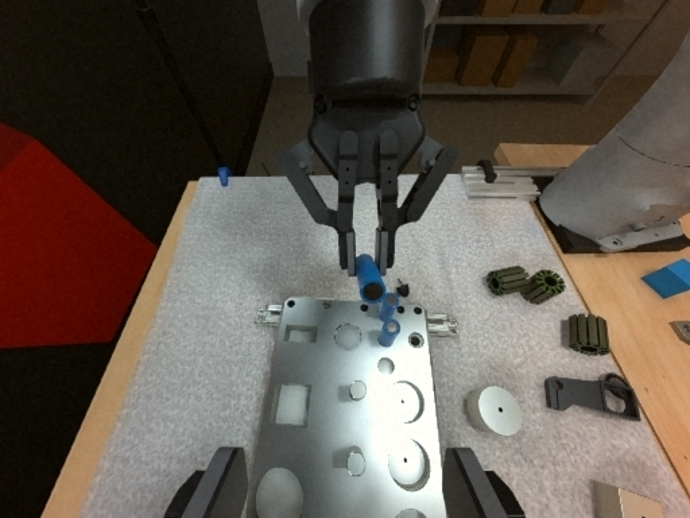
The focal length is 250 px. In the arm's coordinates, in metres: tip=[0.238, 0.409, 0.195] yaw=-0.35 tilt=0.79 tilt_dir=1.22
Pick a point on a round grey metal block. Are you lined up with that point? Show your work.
Round grey metal block: at (497, 401)
Going straight down, the gripper lands at: (344, 430)
Offset right in the image: about 0.177 m
Offset up in the image: about 0.025 m
Image right, in the arm's axes = (cos(yaw), sin(yaw)) = (cos(-0.35), sin(-0.35)) = (0.939, -0.343)
Image up, in the arm's axes = (-sin(yaw), cos(yaw)) = (0.343, 0.939)
Move = offset right * image right + offset up * image up = 0.177 * (0.939, -0.343) + 0.025 * (0.343, 0.939) = (0.175, -0.037) m
Goal = tip + move = (0.238, 0.409) + (0.175, -0.037) = (0.413, 0.372) m
Length of the move = sqrt(0.175^2 + (-0.037)^2) = 0.179 m
Lined up (within 0.02 m)? 0.179 >= 0.02, so no
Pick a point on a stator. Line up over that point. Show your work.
Stator: at (580, 329)
Going straight down, the gripper lands at: (344, 430)
Offset right in the image: about 0.313 m
Offset up in the image: about 0.108 m
Image right, in the arm's axes = (cos(yaw), sin(yaw)) = (cos(-0.35), sin(-0.35)) = (0.939, -0.343)
Image up, in the arm's axes = (-sin(yaw), cos(yaw)) = (0.343, 0.939)
Move = offset right * image right + offset up * image up = 0.313 * (0.939, -0.343) + 0.108 * (0.343, 0.939) = (0.331, -0.006) m
Goal = tip + move = (0.238, 0.409) + (0.331, -0.006) = (0.569, 0.403) m
Length of the move = sqrt(0.331^2 + (-0.006)^2) = 0.331 m
Already lined up (within 0.02 m)? 0.331 >= 0.02, so no
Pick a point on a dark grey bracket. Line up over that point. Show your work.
Dark grey bracket: at (589, 390)
Going straight down, the gripper lands at: (344, 430)
Offset right in the image: about 0.300 m
Offset up in the image: about 0.037 m
Image right, in the arm's axes = (cos(yaw), sin(yaw)) = (cos(-0.35), sin(-0.35)) = (0.939, -0.343)
Image up, in the arm's axes = (-sin(yaw), cos(yaw)) = (0.343, 0.939)
Move = offset right * image right + offset up * image up = 0.300 * (0.939, -0.343) + 0.037 * (0.343, 0.939) = (0.294, -0.068) m
Goal = tip + move = (0.238, 0.409) + (0.294, -0.068) = (0.532, 0.341) m
Length of the move = sqrt(0.294^2 + (-0.068)^2) = 0.302 m
Already lined up (within 0.02 m)? 0.302 >= 0.02, so no
